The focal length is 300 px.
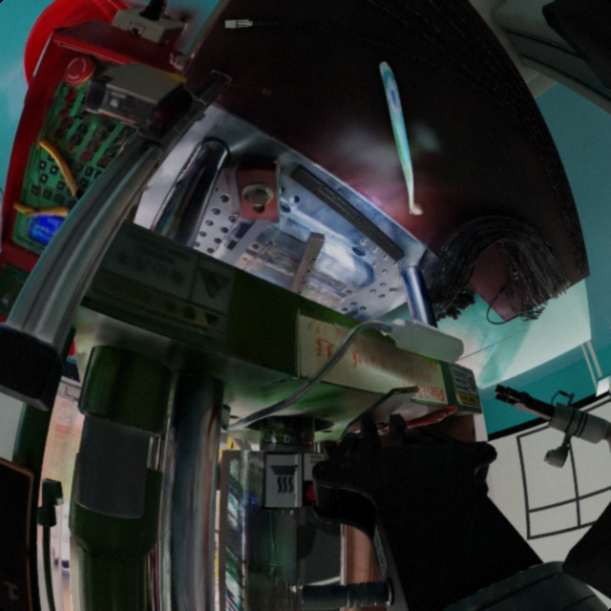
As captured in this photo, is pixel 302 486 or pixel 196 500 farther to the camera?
pixel 302 486

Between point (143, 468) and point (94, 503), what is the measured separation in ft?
0.117

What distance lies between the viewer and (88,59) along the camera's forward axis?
0.628 feet

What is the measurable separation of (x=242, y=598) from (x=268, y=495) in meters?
0.110

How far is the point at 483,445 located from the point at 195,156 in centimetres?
33.1

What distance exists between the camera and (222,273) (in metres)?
0.177

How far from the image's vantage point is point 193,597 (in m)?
0.102

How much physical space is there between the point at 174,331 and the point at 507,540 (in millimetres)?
168

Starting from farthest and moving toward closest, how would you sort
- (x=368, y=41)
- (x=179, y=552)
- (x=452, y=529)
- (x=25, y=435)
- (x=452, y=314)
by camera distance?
1. (x=452, y=314)
2. (x=368, y=41)
3. (x=179, y=552)
4. (x=25, y=435)
5. (x=452, y=529)

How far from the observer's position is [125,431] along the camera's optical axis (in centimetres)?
12.2

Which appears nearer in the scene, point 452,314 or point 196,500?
point 196,500

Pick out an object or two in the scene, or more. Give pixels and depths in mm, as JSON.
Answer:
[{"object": "dark grey bar", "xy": [383, 240], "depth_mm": 404}, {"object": "black cable", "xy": [238, 22], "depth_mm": 173}]

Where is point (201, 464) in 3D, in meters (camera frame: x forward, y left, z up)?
(0.152, 0.062, -0.095)

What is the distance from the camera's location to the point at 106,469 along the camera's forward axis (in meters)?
0.106

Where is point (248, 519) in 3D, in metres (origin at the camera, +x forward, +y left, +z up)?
(0.208, 0.049, -0.187)

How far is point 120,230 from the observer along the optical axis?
14.2cm

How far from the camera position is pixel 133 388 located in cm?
12.9

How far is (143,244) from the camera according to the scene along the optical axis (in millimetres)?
149
